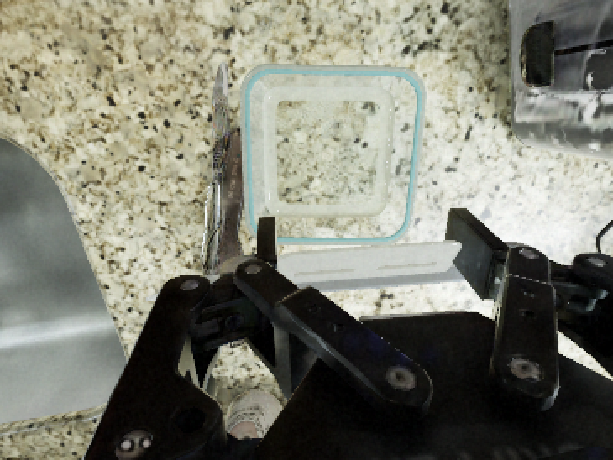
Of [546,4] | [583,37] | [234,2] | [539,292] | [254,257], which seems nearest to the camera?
[539,292]

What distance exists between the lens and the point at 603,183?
42.4 cm

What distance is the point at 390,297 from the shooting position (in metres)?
0.461

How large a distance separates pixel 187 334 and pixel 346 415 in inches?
1.67

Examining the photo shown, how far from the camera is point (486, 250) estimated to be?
5.18 inches

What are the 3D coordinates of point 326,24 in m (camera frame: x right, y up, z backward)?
(0.019, 0.200, -0.360)

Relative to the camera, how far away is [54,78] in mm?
366

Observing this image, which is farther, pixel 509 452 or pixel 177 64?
pixel 177 64

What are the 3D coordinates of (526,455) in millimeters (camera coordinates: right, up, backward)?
(38, -39, -65)

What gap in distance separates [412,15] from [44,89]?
1.205ft

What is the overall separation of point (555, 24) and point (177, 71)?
0.333m

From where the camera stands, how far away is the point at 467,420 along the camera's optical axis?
0.072 metres

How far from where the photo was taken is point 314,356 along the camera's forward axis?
4.11 inches

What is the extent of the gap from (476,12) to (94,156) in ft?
1.348

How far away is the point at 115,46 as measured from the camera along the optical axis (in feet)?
1.178

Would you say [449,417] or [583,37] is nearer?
[449,417]

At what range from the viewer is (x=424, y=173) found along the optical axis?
0.411m
